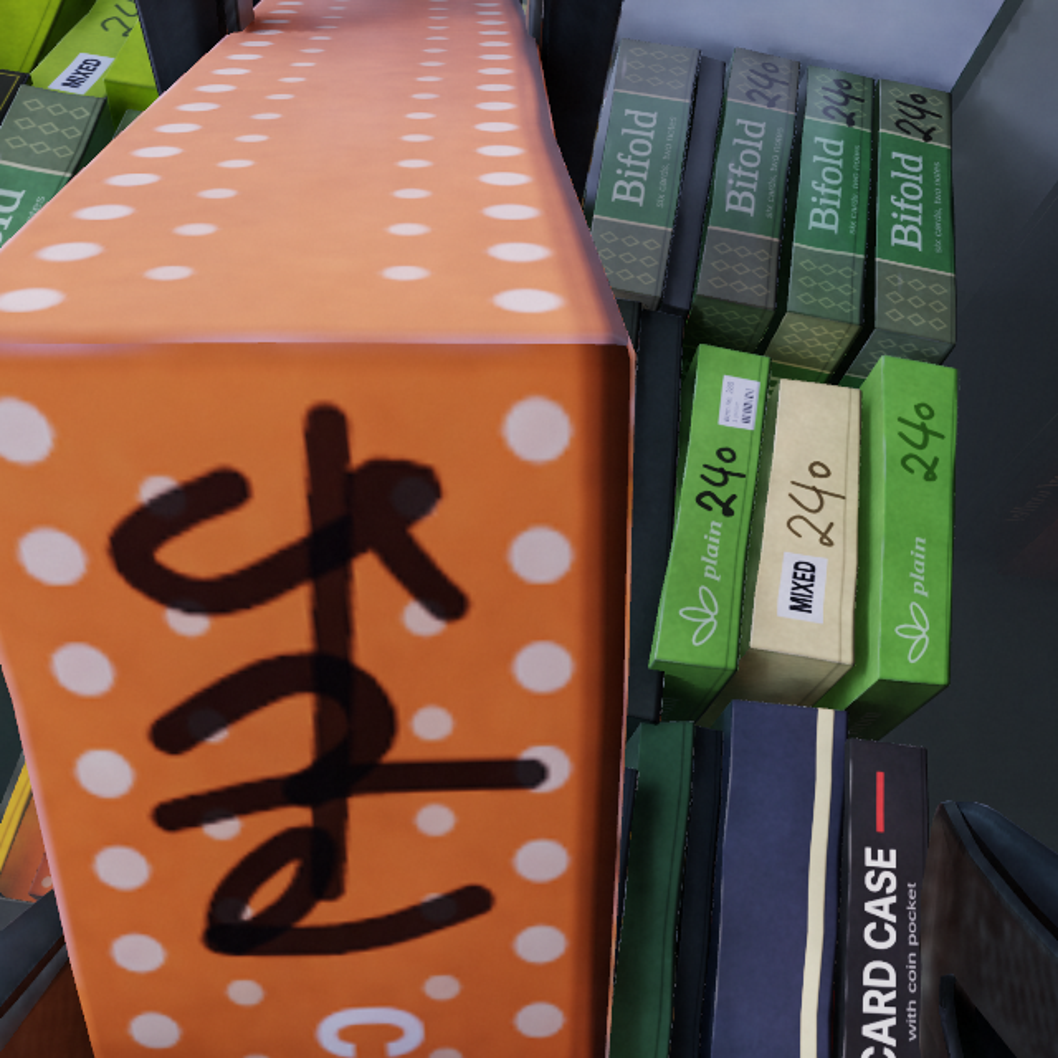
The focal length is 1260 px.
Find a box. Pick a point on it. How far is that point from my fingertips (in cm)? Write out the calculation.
Where the fingertips would meet: pixel (538, 894), depth ≈ 9.5 cm
Box: pixel (710, 435), depth ≈ 39.8 cm
Forward = object depth − fingertip depth = 39.8 − 9.5 = 30.3 cm
Right of the fingertips ≈ 5.7 cm
Down from the fingertips ≈ -5.7 cm
Straight-line distance = √(forward² + right² + down²) = √(30.3² + 5.7² + (-5.7)²) = 31.4 cm
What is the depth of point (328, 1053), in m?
0.07
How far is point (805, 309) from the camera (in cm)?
41.5
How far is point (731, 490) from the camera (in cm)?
38.9
